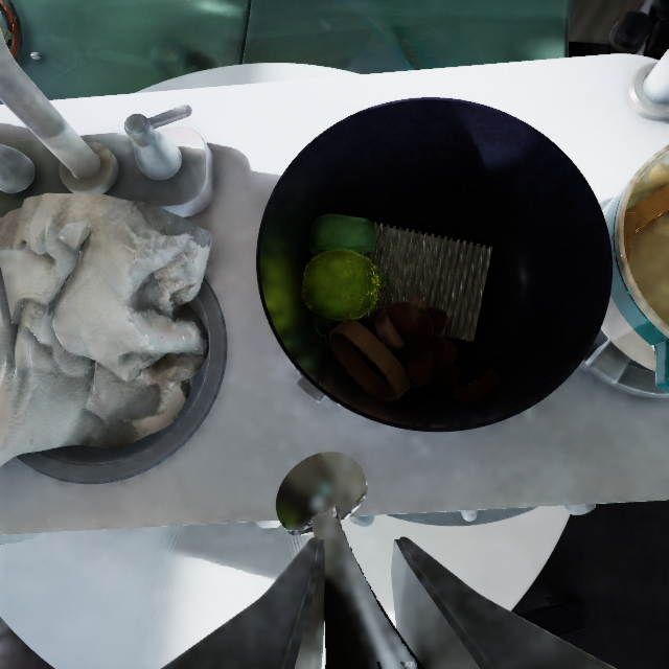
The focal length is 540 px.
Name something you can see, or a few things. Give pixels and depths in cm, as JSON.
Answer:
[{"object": "dark red toy", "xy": [425, 360], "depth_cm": 27.8}, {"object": "brown band", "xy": [356, 373], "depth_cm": 29.4}, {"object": "round yellow-green toy", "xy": [333, 273], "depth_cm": 28.7}]

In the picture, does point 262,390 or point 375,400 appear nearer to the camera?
point 375,400

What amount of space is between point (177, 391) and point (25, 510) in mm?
115

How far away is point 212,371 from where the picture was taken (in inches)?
13.59

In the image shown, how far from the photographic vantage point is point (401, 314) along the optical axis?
277 mm

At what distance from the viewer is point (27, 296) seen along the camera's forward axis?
0.318 m

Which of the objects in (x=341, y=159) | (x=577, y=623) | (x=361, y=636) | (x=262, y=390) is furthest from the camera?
(x=577, y=623)

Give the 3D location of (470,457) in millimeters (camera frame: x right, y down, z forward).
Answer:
(83, 75, 328)

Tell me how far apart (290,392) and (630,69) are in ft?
1.071

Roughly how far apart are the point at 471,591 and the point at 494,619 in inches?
0.41

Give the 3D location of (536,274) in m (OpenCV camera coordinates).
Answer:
(0.115, -0.034, 0.307)

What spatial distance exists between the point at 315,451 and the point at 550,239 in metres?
0.184

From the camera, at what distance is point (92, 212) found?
0.305 m

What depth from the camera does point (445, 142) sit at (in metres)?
0.303

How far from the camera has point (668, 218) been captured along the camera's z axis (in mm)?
324

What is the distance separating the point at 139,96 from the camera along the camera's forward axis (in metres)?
0.394

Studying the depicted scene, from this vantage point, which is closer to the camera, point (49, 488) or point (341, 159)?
point (341, 159)

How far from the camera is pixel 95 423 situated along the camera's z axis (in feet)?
1.161
